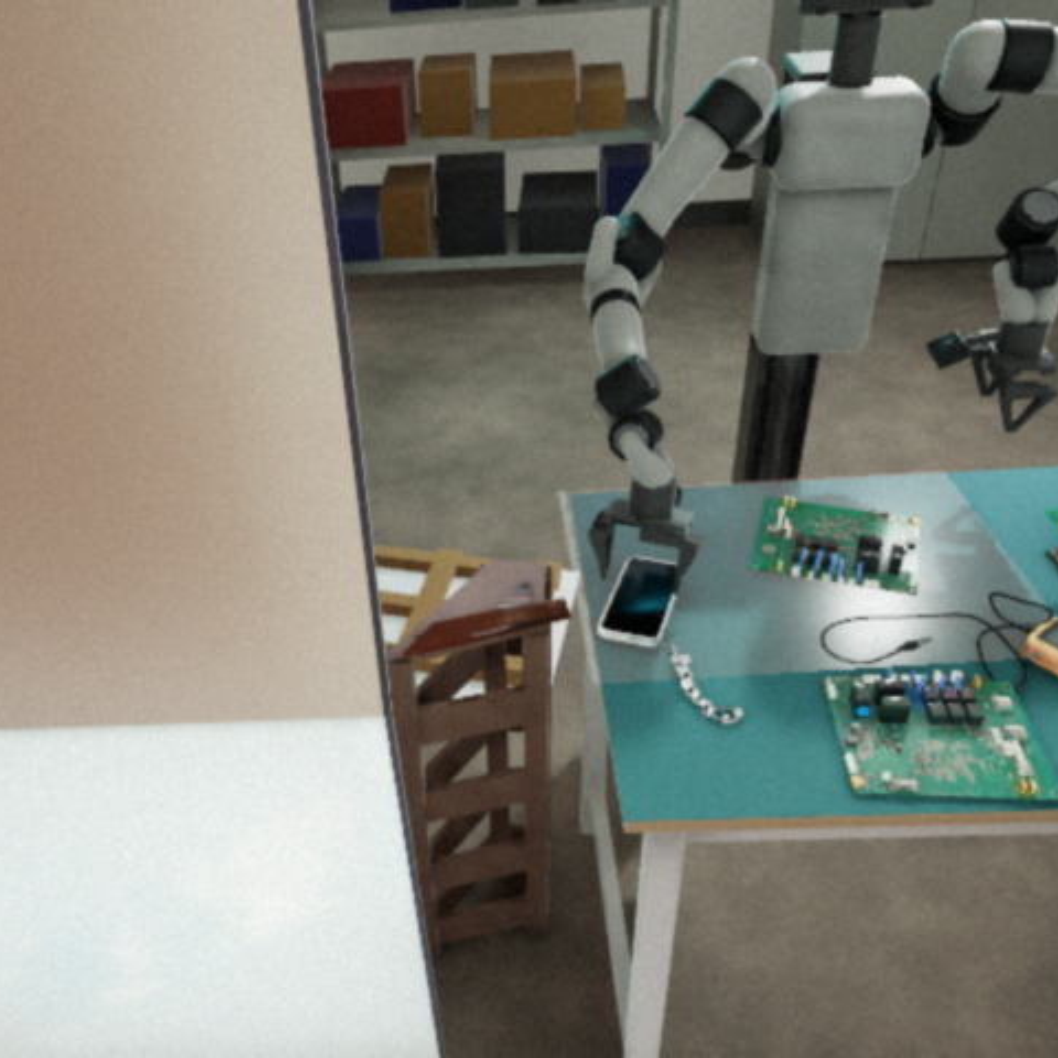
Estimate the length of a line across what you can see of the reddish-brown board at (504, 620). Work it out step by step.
True size ≈ 21.3 cm
Edge pixels: (412, 641), (567, 606)
Apparent size = √((567 − 412)² + (641 − 606)²) = 159 px
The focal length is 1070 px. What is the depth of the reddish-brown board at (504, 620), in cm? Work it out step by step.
Distance from the camera = focal length × true size / apparent size = 1070 × 21.3 / 159 = 143.3 cm
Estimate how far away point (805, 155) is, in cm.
152.7
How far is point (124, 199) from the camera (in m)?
0.818
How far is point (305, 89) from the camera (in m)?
0.765
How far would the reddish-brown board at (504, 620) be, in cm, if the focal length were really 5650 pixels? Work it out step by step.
Distance from the camera = focal length × true size / apparent size = 5650 × 21.3 / 159 = 756.9 cm
